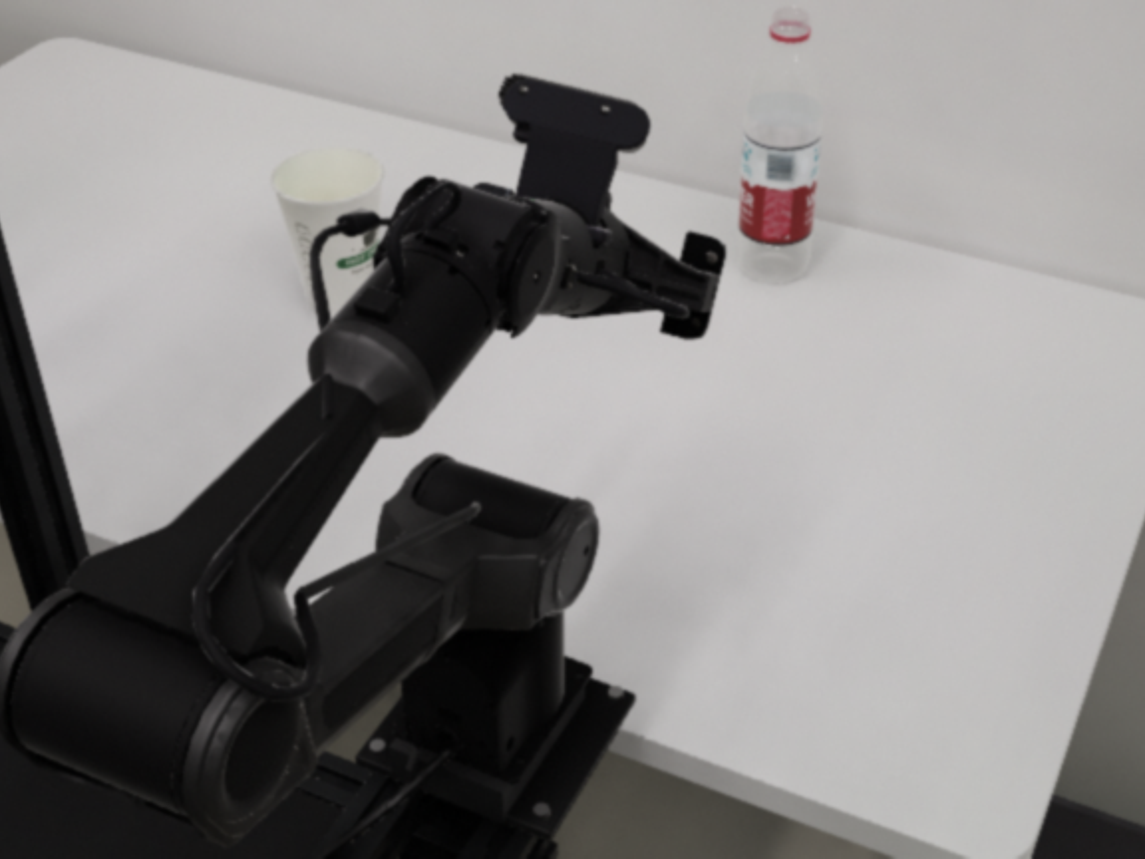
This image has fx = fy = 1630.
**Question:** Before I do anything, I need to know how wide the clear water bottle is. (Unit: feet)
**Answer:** 0.2 feet.

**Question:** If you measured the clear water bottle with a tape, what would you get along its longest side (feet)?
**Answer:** 0.7 feet.

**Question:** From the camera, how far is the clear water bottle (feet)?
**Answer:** 4.3 feet.

